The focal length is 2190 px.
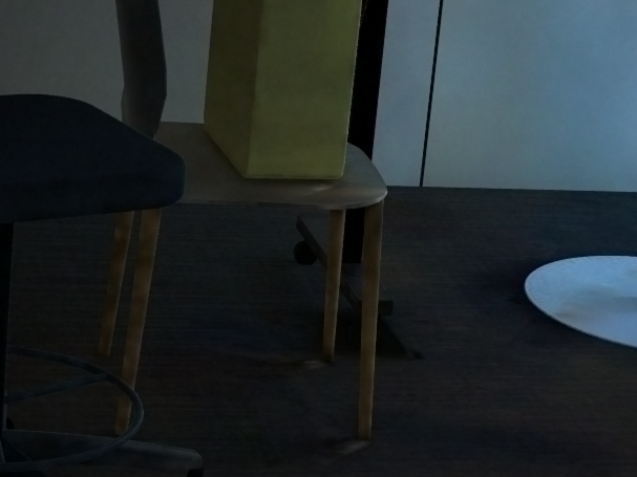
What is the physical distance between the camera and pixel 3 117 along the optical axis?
10.432 ft

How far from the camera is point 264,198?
11.736 feet

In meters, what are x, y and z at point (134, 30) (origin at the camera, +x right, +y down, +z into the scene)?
(-0.297, -0.336, 3.540)

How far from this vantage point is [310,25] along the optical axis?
11.785 feet

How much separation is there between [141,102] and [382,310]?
0.802 metres

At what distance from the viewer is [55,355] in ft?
11.177

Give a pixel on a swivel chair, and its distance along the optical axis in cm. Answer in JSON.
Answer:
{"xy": [61, 139], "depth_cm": 310.0}

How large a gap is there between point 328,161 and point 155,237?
32.1cm

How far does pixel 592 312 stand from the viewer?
14.771ft

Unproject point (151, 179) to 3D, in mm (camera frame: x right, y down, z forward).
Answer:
(-228, -80, 2990)

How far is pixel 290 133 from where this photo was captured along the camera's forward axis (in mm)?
3645

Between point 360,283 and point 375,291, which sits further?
point 360,283

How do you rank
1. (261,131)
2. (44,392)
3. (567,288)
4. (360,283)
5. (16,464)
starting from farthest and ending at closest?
(567,288) → (360,283) → (261,131) → (44,392) → (16,464)

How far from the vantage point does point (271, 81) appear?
3.605 m

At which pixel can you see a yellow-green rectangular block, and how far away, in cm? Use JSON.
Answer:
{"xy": [252, 116], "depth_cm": 362.0}

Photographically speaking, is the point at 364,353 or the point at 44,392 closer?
the point at 44,392

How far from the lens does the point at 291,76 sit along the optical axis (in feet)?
11.850

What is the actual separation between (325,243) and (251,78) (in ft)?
2.899

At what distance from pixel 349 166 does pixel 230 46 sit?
11.58 inches
